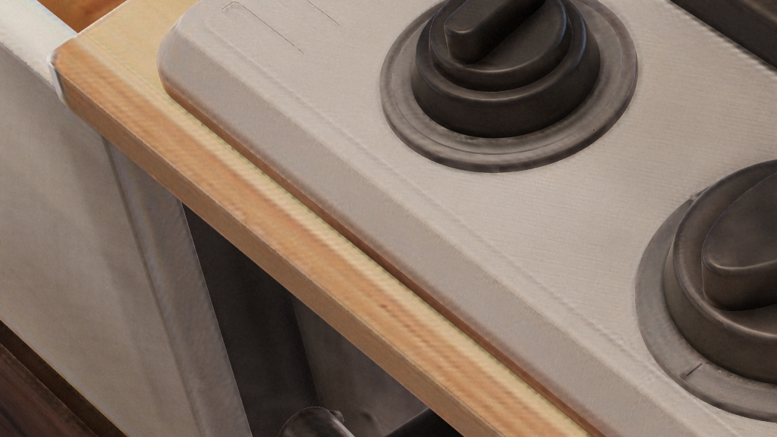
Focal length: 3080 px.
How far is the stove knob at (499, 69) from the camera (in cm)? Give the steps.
Real span: about 3.5 cm
Opposite edges: (412, 69), (600, 69)
Span in the image = 600 - 412 = 188 px
Depth = focal length * real span / span in the image = 3080 * 3.5 / 188 = 57.3 cm
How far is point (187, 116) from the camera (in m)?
0.61
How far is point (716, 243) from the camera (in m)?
0.52
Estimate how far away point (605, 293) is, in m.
0.55
